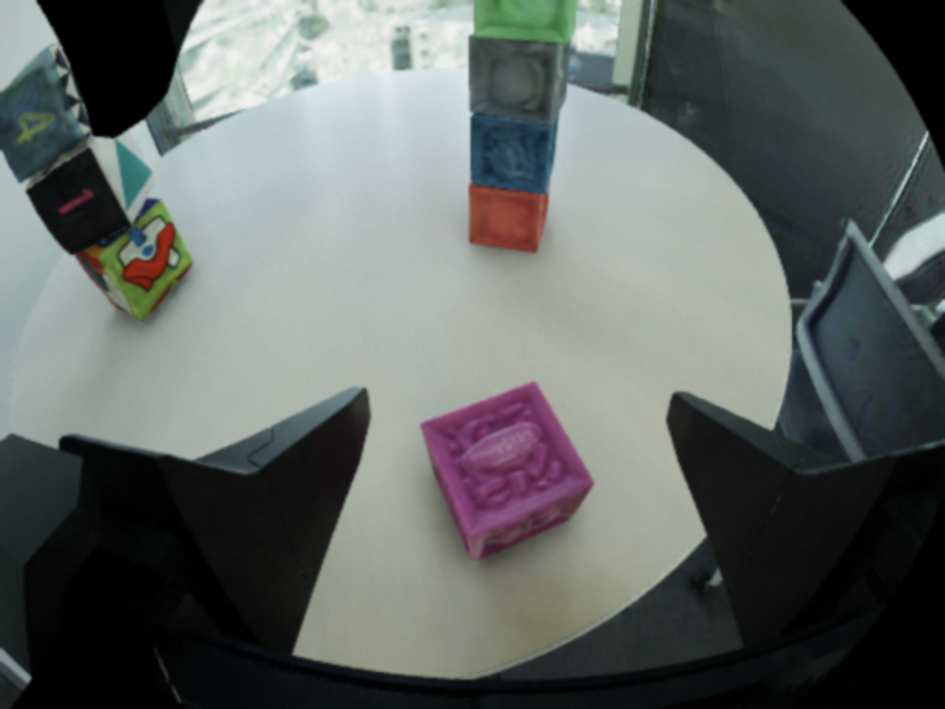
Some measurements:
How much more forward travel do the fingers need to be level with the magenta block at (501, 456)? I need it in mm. About 34 millimeters
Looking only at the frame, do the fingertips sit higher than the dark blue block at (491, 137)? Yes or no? No
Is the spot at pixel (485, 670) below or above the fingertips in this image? Below
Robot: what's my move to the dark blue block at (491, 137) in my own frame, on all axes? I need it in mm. 9 millimeters to the left, 92 millimeters up and 186 millimeters forward
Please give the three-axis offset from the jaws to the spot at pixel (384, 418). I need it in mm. 68 millimeters to the left, 66 millimeters down and 98 millimeters forward
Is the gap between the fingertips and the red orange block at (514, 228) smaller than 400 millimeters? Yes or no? Yes
